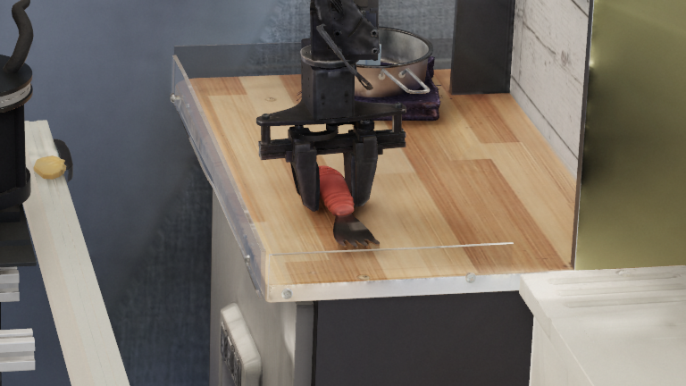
Seen from the camera, point 356,189 lies at a depth of 1.8 m.
Seen from the camera, the fork near 343,200 lies at a depth of 1.8 m.
The estimated distance from point 300,177 to point 401,88 is 0.2 m.
The direct distance between point 22,181 and the fork near 343,200 works out to 0.2 m.
Looking through the camera, point 238,324 is about 1.9 m away.
Point 401,88 appears at a camera distance of 2.0 m.
In this image, the depth of point 372,127 is roughly 1.8 m.
The distance between the lens and point 332,185 is 1.8 m.
